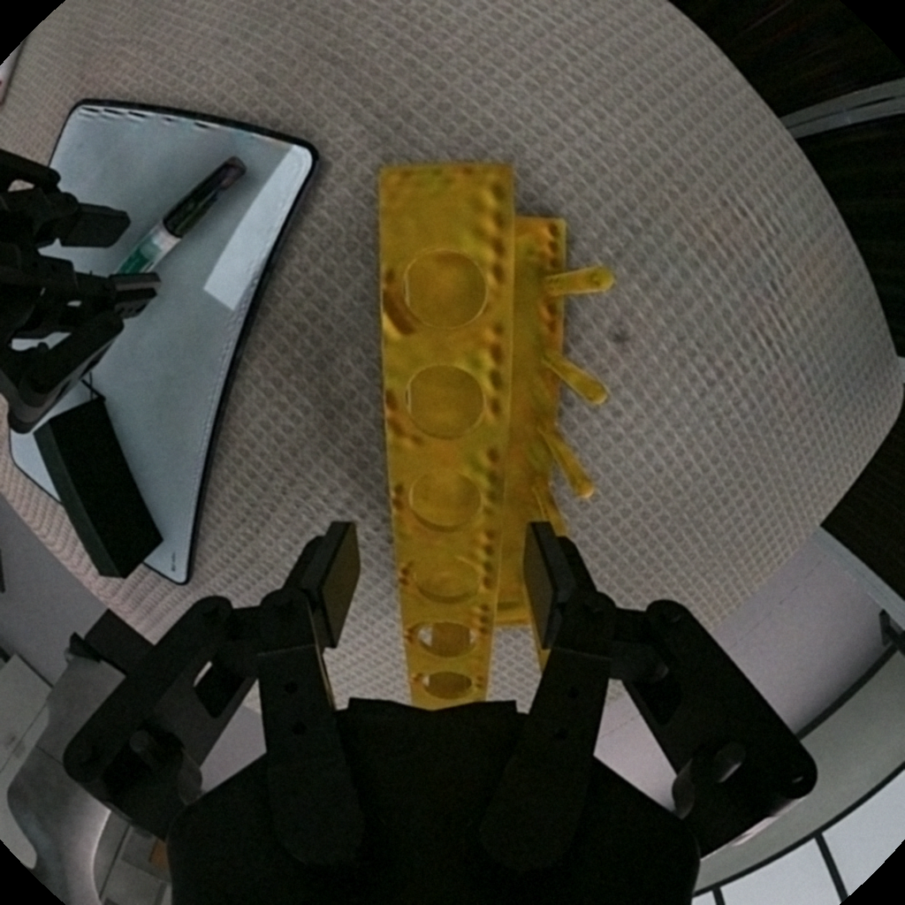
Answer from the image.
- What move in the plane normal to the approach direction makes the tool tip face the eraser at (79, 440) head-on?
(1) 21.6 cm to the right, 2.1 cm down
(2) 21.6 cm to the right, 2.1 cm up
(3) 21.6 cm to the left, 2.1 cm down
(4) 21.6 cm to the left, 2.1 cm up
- (4) 21.6 cm to the left, 2.1 cm up
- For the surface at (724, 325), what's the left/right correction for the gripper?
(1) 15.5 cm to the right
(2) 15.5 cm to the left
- (1) 15.5 cm to the right
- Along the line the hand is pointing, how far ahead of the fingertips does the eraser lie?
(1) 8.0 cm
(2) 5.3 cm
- (2) 5.3 cm
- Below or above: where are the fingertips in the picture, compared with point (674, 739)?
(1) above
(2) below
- (1) above
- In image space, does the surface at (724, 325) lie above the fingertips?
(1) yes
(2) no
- (1) yes
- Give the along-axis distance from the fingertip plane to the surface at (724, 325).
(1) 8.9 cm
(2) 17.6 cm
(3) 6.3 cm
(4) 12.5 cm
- (1) 8.9 cm
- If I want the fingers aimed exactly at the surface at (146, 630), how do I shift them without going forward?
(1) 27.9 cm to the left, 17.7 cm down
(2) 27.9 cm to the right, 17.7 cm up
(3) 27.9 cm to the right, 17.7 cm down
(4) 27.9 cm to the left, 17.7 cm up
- (1) 27.9 cm to the left, 17.7 cm down
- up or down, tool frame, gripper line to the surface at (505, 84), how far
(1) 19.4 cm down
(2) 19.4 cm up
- (2) 19.4 cm up
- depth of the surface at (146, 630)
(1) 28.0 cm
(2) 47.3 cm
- (1) 28.0 cm
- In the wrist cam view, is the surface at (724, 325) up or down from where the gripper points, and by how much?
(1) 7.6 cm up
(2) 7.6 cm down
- (1) 7.6 cm up
